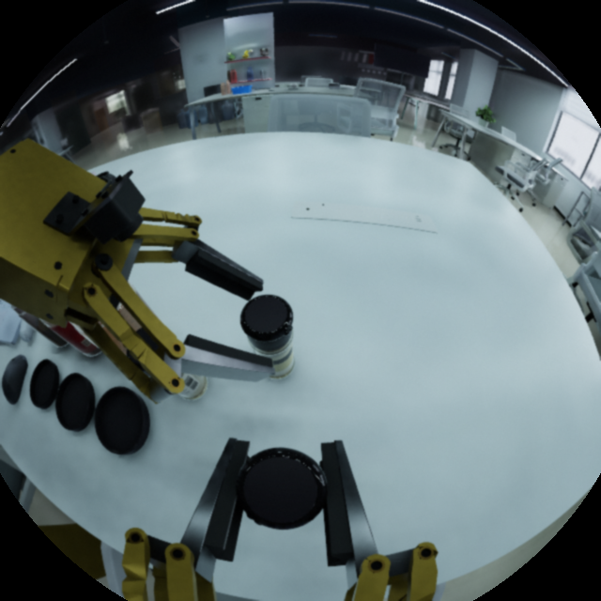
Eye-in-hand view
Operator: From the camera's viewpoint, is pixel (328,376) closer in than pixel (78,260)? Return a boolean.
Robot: False
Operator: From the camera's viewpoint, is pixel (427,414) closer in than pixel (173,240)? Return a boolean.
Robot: False
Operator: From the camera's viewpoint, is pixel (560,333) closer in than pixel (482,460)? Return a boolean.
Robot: False
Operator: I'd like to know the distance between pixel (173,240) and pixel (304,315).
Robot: 18.4cm
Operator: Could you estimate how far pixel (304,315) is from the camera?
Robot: 30.4cm
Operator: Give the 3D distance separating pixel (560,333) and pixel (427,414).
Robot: 38.7cm
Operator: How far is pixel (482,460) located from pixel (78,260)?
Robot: 39.9cm
